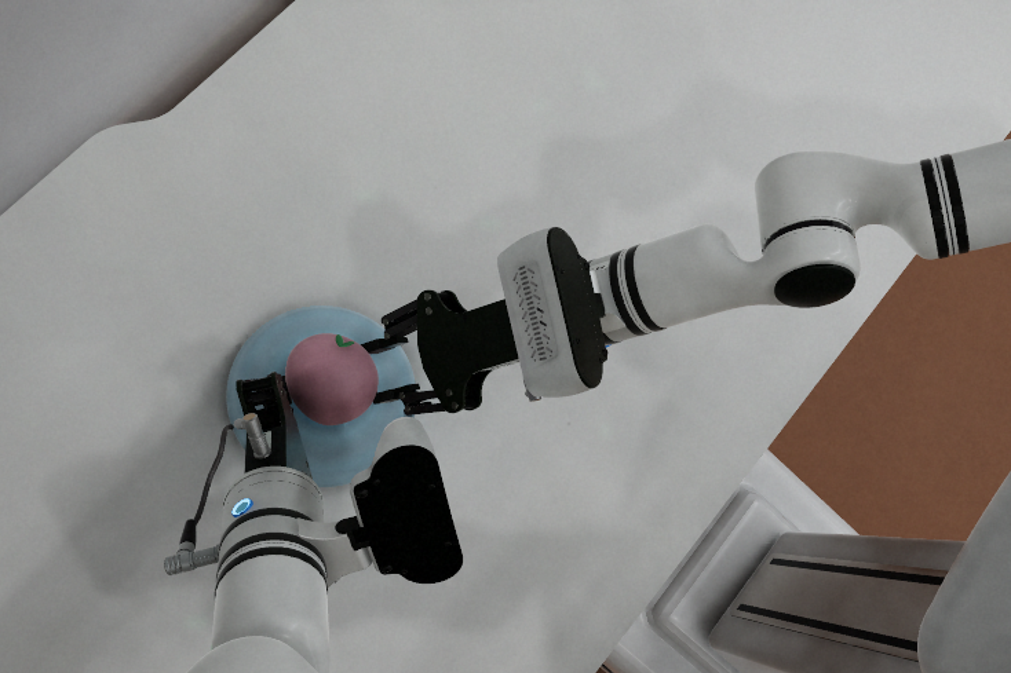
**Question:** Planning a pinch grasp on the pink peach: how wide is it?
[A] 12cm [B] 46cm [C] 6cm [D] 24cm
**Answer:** C

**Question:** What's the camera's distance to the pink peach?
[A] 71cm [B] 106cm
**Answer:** A

